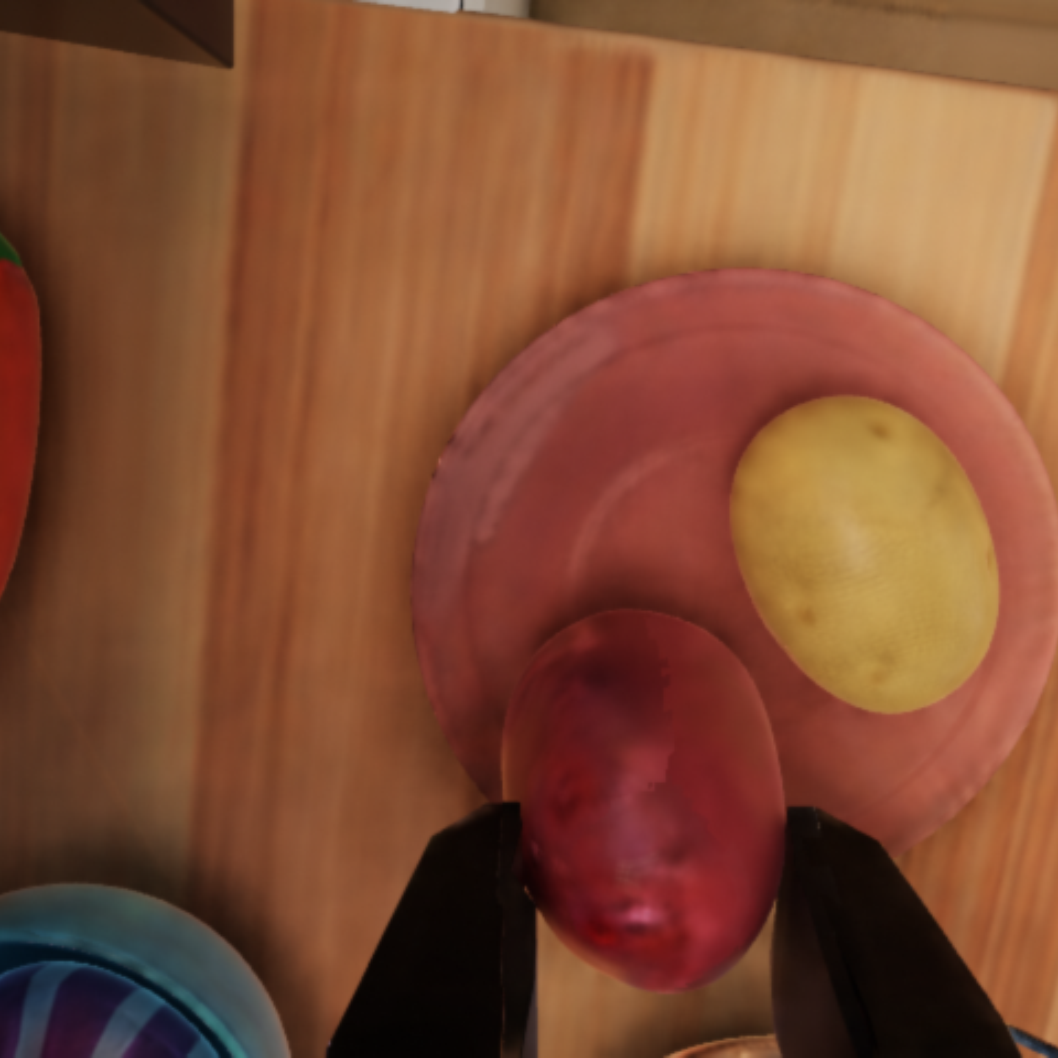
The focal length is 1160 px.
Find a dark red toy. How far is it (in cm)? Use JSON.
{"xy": [664, 867], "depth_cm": 11.9}
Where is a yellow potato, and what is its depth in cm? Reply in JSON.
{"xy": [823, 536], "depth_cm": 14.9}
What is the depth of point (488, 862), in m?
0.126
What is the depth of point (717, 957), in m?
0.122
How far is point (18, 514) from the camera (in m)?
0.169
